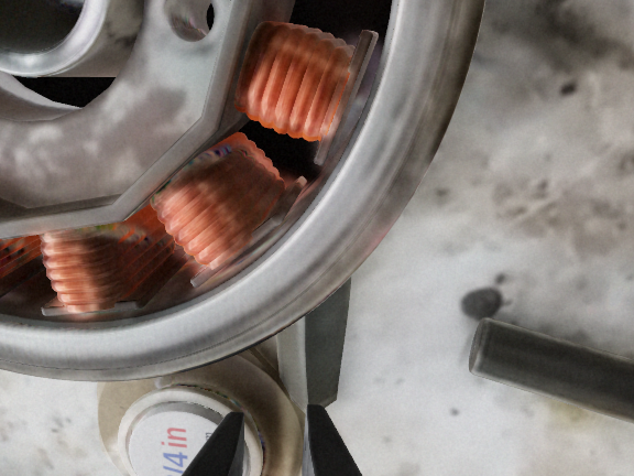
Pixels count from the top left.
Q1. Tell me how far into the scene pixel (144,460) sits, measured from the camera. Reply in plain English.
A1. The camera is 12.9 cm from pixel (144,460).

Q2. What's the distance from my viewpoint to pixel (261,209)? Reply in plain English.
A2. Estimated at 7.5 cm.

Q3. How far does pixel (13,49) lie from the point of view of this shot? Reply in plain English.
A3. Its depth is about 7.8 cm.

